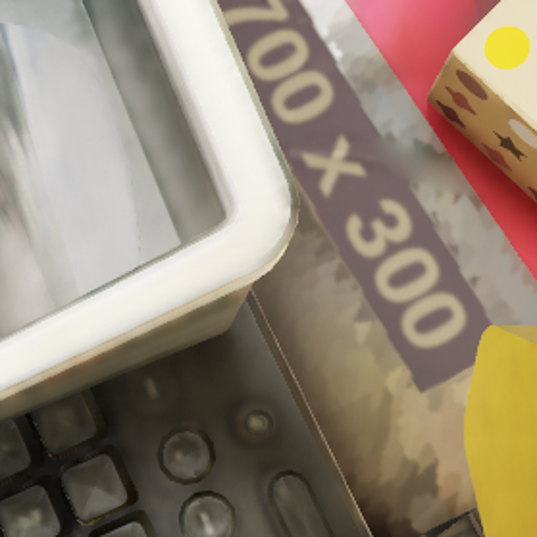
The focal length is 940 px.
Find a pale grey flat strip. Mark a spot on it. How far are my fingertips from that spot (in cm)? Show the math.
Where the fingertips would meet: at (99, 365), depth ≈ 9.4 cm
Pale grey flat strip: at (64, 95), depth ≈ 25.3 cm
Ahead = object depth − fingertip depth = 25.3 − 9.4 = 15.9 cm
Right of the fingertips ≈ -1.6 cm
Down from the fingertips ≈ -6.3 cm
Total distance = √(ahead² + right² + down²) = √(15.9² + (-1.6)² + (-6.3)²) = 17.2 cm
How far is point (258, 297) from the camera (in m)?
0.278
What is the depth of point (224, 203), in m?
0.113
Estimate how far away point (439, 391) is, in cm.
27.2
